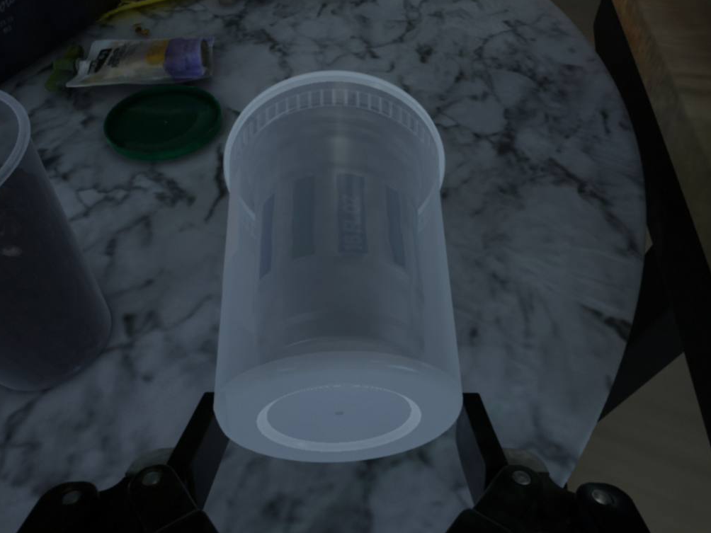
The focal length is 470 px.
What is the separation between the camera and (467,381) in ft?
0.792

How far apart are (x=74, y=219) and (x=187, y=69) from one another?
0.156 meters

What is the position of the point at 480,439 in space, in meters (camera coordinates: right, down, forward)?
(0.038, 0.053, 0.143)

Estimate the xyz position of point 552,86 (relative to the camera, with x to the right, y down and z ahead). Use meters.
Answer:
(0.169, -0.154, 0.405)

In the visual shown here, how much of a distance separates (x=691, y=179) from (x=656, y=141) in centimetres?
13.0

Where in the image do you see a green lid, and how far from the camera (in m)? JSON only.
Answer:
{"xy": [151, 129], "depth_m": 0.360}

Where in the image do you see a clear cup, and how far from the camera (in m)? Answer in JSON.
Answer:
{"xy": [312, 379], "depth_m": 0.138}

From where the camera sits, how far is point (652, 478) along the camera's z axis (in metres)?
0.915

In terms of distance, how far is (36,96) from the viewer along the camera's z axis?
390mm

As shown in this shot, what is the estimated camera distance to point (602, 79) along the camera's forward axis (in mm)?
412

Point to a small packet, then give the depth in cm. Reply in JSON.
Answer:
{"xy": [196, 61], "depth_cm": 38.2}

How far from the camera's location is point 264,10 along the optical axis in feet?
1.592

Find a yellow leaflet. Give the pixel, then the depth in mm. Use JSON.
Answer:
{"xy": [132, 3], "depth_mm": 479}

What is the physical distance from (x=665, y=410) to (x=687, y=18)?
2.924 feet

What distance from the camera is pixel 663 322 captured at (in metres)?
0.488

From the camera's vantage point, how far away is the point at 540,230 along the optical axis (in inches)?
11.99

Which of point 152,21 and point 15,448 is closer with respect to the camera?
point 15,448

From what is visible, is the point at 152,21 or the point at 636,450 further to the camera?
the point at 636,450

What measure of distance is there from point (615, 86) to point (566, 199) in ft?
0.522

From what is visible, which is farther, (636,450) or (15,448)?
(636,450)

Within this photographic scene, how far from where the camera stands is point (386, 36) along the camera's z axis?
0.455m
